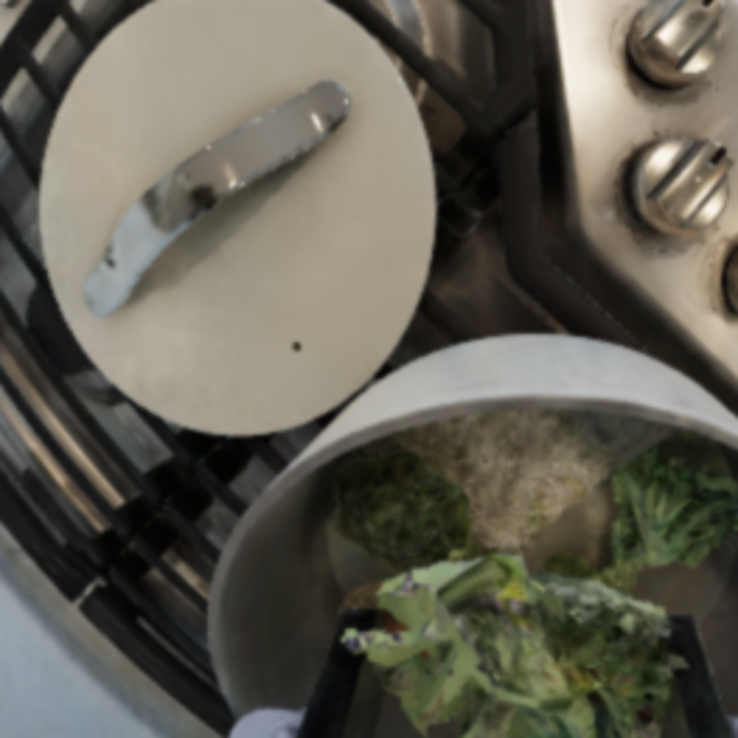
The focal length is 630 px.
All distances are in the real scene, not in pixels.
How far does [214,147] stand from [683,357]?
0.747ft

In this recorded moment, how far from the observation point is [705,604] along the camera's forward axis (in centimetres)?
24.8

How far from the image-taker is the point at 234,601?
0.20 metres

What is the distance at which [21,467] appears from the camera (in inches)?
15.59

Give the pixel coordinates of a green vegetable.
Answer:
[540, 674]

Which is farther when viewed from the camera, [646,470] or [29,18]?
[29,18]

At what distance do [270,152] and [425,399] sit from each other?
0.12 meters

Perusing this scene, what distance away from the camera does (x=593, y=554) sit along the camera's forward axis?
10.27 inches

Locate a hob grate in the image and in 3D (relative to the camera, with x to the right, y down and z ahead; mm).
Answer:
(211,708), at (-105, 213, 352)

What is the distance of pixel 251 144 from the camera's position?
0.23 m

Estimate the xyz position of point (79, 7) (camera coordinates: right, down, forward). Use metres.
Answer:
(-0.191, -0.201, 0.317)

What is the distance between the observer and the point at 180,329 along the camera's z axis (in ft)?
0.90

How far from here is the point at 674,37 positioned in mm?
201

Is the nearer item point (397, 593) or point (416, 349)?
point (397, 593)

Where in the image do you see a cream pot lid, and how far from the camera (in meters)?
(265,161), 0.230 meters

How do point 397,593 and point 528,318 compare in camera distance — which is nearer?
point 397,593

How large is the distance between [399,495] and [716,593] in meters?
0.15

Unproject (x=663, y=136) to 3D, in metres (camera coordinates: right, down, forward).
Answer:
(0.132, -0.102, 0.246)

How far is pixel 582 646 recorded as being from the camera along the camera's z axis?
0.10m

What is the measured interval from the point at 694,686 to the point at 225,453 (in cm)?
26.2
